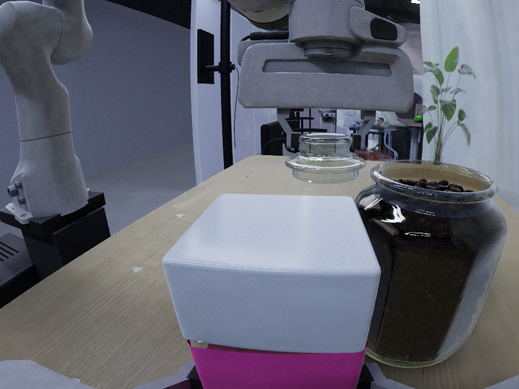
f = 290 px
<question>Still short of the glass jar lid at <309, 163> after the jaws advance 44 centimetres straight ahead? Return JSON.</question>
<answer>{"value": false}</answer>
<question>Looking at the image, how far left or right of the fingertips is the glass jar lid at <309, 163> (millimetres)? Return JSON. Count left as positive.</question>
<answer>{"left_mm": -25}</answer>
